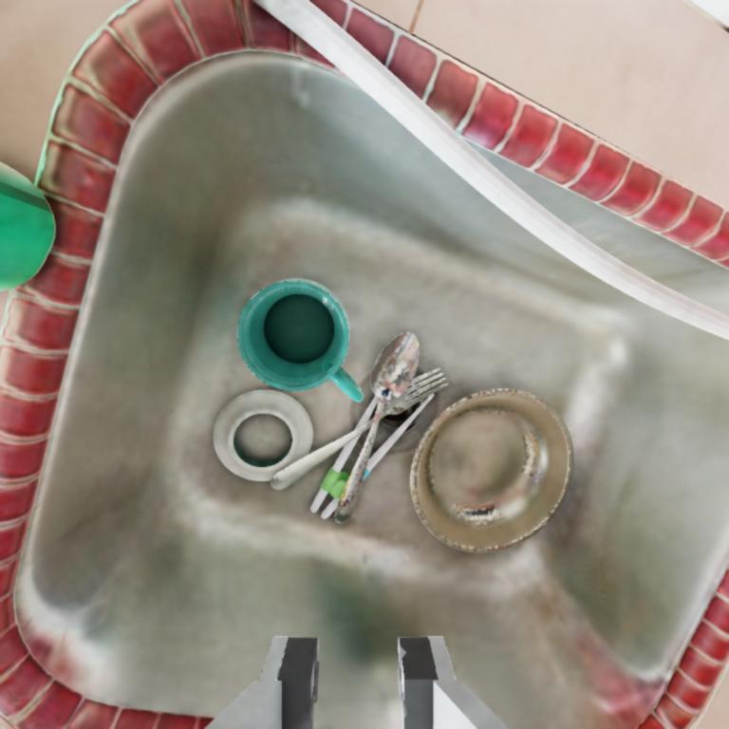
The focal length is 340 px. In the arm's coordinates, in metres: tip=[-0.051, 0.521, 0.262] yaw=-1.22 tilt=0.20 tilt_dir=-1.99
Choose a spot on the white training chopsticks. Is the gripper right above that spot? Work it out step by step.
White training chopsticks: at (328, 484)
Going straight down, the gripper lands at: (329, 428)
Gap right in the picture ≈ -0.002 m
Gap up in the picture ≈ -0.048 m
Picture right, in the arm's axes = (cos(yaw), sin(yaw)) = (cos(-1.22), sin(-1.22)) = (0.344, -0.939)
Picture up, in the arm's axes = (-sin(yaw), cos(yaw)) = (0.939, 0.344)
Move = gap right × picture right + gap up × picture up = -0.002 × (0.344, -0.939) + (-0.048) × (0.939, 0.344) = (-0.046, -0.015) m
New position = tip + move = (-0.051, 0.521) + (-0.046, -0.015) = (-0.097, 0.506) m
Distance to move = √((-0.046)² + (-0.015)²) = 0.048 m
Lined up (within 0.02 m)? 0.048 ≥ 0.02, so no
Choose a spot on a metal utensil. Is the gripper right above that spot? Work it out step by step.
Metal utensil: at (312, 459)
Going straight down, the gripper lands at: (329, 428)
Gap right in the picture ≈ -0.016 m
Gap up in the picture ≈ -0.024 m
Picture right, in the arm's axes = (cos(yaw), sin(yaw)) = (cos(-1.22), sin(-1.22)) = (0.344, -0.939)
Picture up, in the arm's axes = (-sin(yaw), cos(yaw)) = (0.939, 0.344)
Move = gap right × picture right + gap up × picture up = -0.016 × (0.344, -0.939) + (-0.024) × (0.939, 0.344) = (-0.028, 0.007) m
New position = tip + move = (-0.051, 0.521) + (-0.028, 0.007) = (-0.079, 0.528) m
Distance to move = √((-0.028)² + 0.007²) = 0.029 m
Lined up (within 0.02 m)? 0.029 ≥ 0.02, so no
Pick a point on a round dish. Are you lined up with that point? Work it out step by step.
Round dish: at (521, 443)
Going straight down, the gripper lands at: (329, 428)
Gap right in the picture ≈ 0.196 m
Gap up in the picture ≈ -0.025 m
Picture right, in the arm's axes = (cos(yaw), sin(yaw)) = (cos(-1.22), sin(-1.22)) = (0.344, -0.939)
Picture up, in the arm's axes = (-sin(yaw), cos(yaw)) = (0.939, 0.344)
Move = gap right × picture right + gap up × picture up = 0.196 × (0.344, -0.939) + (-0.025) × (0.939, 0.344) = (0.044, -0.193) m
New position = tip + move = (-0.051, 0.521) + (0.044, -0.193) = (-0.007, 0.328) m
Distance to move = √(0.044² + (-0.193)²) = 0.198 m
Lined up (within 0.02 m)? 0.198 ≥ 0.02, so no
